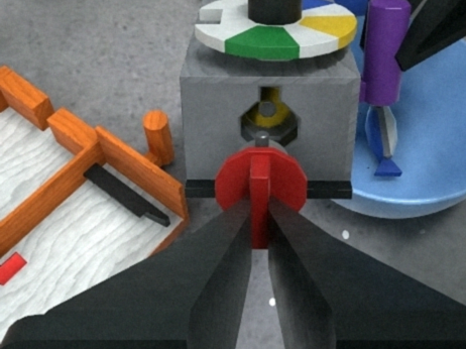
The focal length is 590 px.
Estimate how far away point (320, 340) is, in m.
0.099
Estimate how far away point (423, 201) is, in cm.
28.5
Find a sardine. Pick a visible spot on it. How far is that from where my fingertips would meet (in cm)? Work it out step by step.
Where the fingertips would meet: at (259, 205), depth ~ 16.5 cm
Sardine: at (385, 130), depth ~ 34.8 cm
Ahead = object depth - fingertip depth = 34.8 - 16.5 = 18.3 cm
Right of the fingertips ~ 7.4 cm
Down from the fingertips ~ -2.0 cm
Total distance = sqrt(ahead**2 + right**2 + down**2) = sqrt(18.3**2 + 7.4**2 + (-2.0)**2) = 19.8 cm
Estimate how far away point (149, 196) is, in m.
0.331
